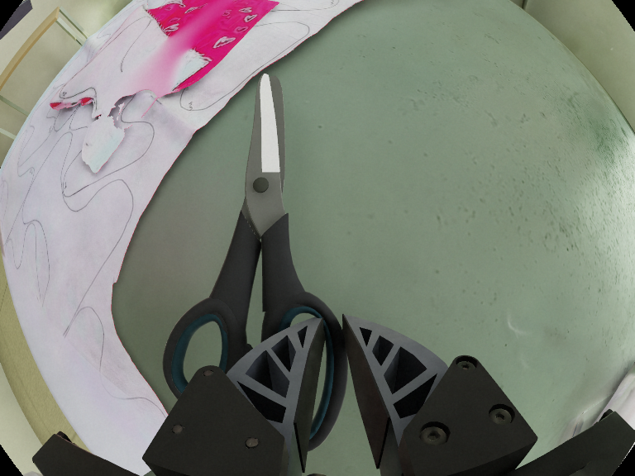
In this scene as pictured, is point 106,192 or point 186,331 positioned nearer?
point 186,331

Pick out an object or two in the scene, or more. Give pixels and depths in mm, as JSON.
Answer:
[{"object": "black handled scissors", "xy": [260, 182], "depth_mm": 123}]

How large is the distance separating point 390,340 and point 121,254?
0.785 ft

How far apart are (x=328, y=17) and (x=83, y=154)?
32.7 centimetres

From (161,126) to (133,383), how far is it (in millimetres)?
253

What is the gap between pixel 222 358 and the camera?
10.8cm

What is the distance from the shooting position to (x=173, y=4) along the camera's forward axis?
25.1cm

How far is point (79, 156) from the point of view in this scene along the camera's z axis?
0.216 m

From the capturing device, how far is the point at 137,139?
21.4cm

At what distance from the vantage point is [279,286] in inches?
4.43

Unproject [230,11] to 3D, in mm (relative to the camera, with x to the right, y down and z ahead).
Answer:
(-115, -298, 237)

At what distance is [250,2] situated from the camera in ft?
0.784

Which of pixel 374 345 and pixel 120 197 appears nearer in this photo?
pixel 374 345

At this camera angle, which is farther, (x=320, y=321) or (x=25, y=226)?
(x=25, y=226)

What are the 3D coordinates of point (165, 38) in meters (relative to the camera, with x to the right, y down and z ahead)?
(-0.201, -0.265, 0.232)

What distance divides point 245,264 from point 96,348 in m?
0.228

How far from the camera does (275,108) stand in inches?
5.30

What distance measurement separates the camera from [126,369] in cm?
17.8
